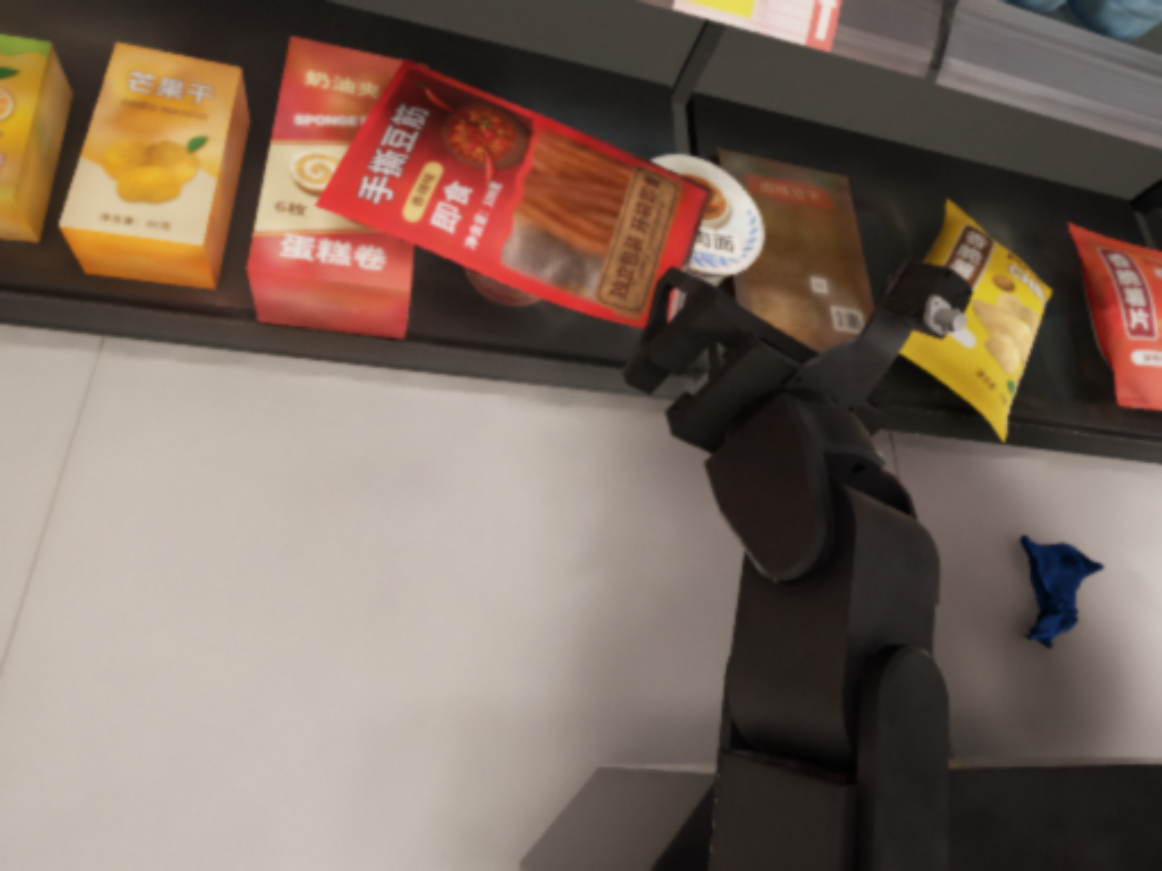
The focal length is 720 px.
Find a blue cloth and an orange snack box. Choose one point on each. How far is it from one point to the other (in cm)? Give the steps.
Blue cloth: pixel (1051, 572), depth ≈ 80.2 cm
Orange snack box: pixel (164, 168), depth ≈ 54.1 cm
Gap in the image plane ≈ 91.3 cm
Depth gap = 80.2 - 54.1 = 26.1 cm
Distance = √(gap in the image plane² + depth gap²) = √(91.3² + 26.1²) = 95.0 cm
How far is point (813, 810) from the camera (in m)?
0.253
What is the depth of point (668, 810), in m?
0.386
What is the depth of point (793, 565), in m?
0.283
